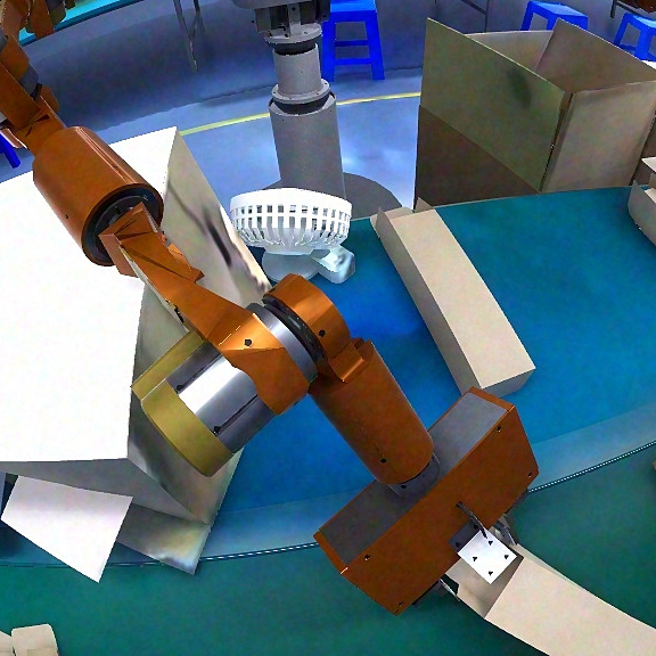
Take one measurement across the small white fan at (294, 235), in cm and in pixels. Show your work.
Real size ≈ 12.3 cm
Edge pixels: (239, 235), (347, 235)
Size in the image = 347 − 239 = 108 px
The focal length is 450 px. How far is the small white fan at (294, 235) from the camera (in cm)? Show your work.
Distance from the camera = focal length × real size ÷ size in the image = 450 × 12.3 ÷ 108 = 51.2 cm
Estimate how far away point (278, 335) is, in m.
0.192
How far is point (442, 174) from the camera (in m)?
1.012
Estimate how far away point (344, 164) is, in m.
2.029
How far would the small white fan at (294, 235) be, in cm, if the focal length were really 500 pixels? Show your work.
Distance from the camera = focal length × real size ÷ size in the image = 500 × 12.3 ÷ 108 = 56.9 cm
